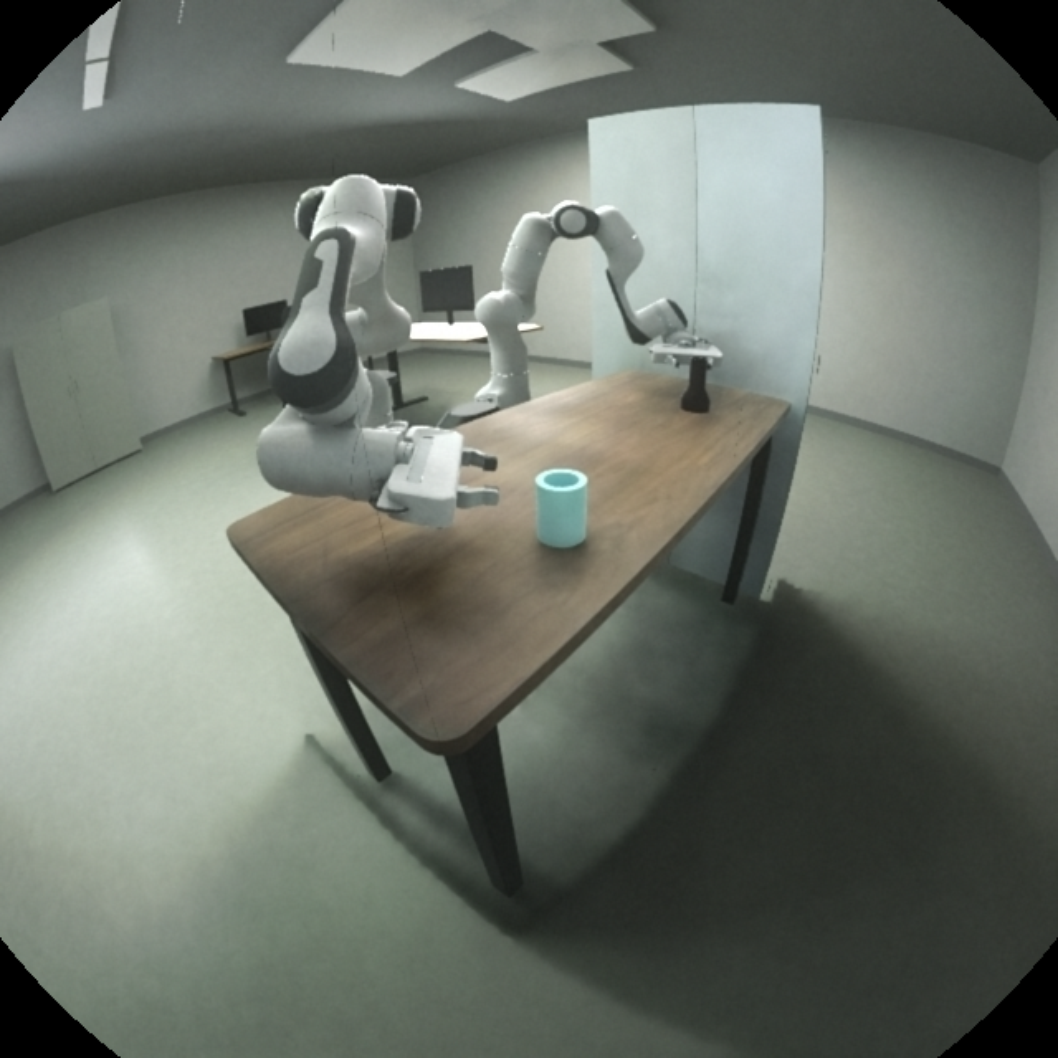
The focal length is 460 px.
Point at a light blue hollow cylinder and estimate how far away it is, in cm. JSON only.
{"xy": [566, 500], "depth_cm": 54.5}
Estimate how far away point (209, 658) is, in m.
1.364
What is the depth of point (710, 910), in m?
0.694
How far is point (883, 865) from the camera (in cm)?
66.3
